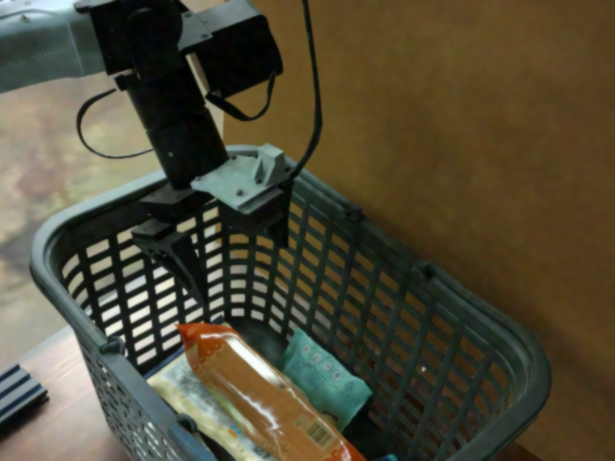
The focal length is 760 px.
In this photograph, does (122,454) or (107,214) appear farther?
(122,454)

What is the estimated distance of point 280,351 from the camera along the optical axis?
939 millimetres

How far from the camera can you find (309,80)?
85.4 cm

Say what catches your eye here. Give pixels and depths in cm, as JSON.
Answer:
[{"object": "teal wipes pack", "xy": [336, 388], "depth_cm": 83.5}, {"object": "dark grey plastic basket", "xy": [451, 296], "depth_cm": 69.8}]

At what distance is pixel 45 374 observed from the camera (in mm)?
921

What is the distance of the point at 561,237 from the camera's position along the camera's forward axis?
0.736 m

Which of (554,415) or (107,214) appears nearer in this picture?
(107,214)

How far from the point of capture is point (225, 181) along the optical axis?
604 mm

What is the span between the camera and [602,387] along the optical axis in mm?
791

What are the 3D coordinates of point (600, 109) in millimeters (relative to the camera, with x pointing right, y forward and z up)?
(245, 637, 101)

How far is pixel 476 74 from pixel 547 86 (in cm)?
7.0

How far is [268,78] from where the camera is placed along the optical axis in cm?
64.5

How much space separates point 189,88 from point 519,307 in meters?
0.428

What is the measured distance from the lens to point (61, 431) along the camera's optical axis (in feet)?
2.830

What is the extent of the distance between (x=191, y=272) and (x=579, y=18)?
14.79 inches

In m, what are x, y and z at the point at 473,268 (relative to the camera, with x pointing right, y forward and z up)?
(0.182, 0.832, -0.042)

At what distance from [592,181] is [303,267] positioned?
1.444ft

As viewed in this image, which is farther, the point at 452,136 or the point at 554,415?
the point at 554,415
